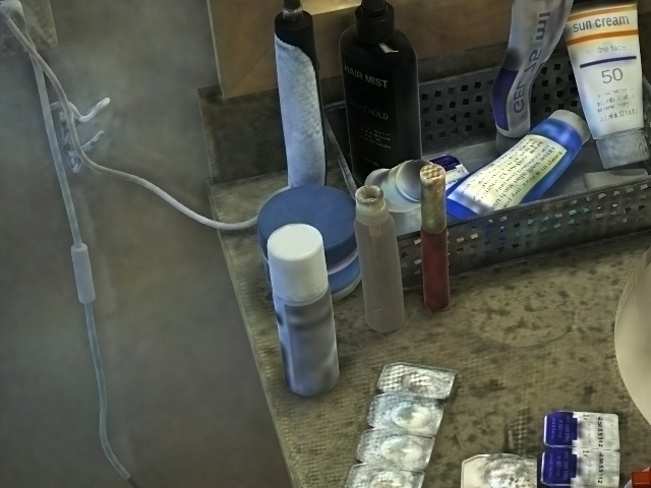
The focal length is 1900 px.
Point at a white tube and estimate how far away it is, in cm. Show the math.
Location: (617, 88)
Edges: (576, 85), (641, 80)
Size in pixels = √((641 − 576)² + (85 − 80)²) = 65 px
True size ≈ 4.6 cm
Distance from the camera = focal length × true size ÷ size in pixels = 1900 × 4.6 ÷ 65 = 134.5 cm
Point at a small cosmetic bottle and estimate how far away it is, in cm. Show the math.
Location: (385, 315)
Edges: (359, 260), (398, 255)
Size in pixels = √((398 − 359)² + (260 − 255)²) = 39 px
True size ≈ 2.6 cm
Distance from the camera = focal length × true size ÷ size in pixels = 1900 × 2.6 ÷ 39 = 126.7 cm
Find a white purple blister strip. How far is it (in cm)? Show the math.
Location: (586, 466)
Edges: (549, 449), (620, 449)
Size in pixels = 620 − 549 = 71 px
True size ≈ 4.3 cm
Distance from the camera = focal length × true size ÷ size in pixels = 1900 × 4.3 ÷ 71 = 115.1 cm
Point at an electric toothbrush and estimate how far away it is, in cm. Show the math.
Location: (299, 151)
Edges: (279, 101), (322, 97)
Size in pixels = √((322 − 279)² + (101 − 97)²) = 43 px
True size ≈ 2.9 cm
Distance from the camera = focal length × true size ÷ size in pixels = 1900 × 2.9 ÷ 43 = 128.1 cm
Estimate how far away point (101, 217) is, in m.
1.407
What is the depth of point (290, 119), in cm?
128.7
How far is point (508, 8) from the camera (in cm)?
134.7
